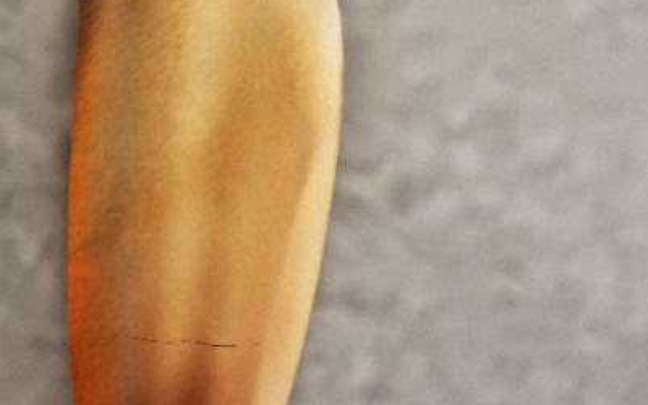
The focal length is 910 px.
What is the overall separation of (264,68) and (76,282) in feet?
0.299

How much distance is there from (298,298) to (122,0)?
4.14 inches

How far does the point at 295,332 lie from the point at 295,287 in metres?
0.015

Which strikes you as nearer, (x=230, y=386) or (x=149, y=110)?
(x=149, y=110)

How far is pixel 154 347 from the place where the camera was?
0.274 metres

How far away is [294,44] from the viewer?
254mm

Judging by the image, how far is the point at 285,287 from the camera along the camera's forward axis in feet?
0.925

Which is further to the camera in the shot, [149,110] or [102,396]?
[102,396]

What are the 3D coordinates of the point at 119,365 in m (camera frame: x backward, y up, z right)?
(-0.278, -0.050, -0.063)

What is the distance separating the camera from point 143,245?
0.268 metres

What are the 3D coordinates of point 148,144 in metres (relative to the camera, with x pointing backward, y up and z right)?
(-0.261, 0.017, -0.051)

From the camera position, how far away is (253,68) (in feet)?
0.834

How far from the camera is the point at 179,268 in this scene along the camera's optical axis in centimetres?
26.8

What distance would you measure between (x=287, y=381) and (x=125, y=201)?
0.256 ft

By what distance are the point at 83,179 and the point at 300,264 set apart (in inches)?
2.82

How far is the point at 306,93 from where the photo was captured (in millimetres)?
260

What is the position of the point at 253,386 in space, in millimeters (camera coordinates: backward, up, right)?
(-284, -56, -22)

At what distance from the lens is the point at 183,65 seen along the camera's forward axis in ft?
0.828

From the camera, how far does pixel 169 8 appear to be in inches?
9.87

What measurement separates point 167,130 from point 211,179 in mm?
19
